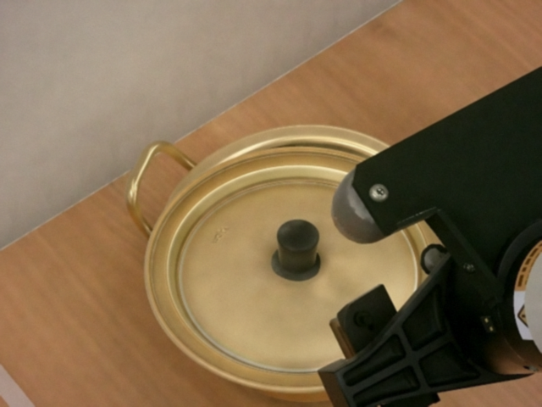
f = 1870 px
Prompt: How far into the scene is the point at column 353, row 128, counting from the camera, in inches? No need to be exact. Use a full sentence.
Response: Along the camera's viewing axis, the point at column 353, row 128 is 46 inches out.

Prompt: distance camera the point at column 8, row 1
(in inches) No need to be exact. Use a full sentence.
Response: The range from the camera to the point at column 8, row 1 is 37 inches.

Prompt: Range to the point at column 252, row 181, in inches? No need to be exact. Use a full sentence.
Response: The distance from the camera to the point at column 252, row 181 comes out to 42 inches.

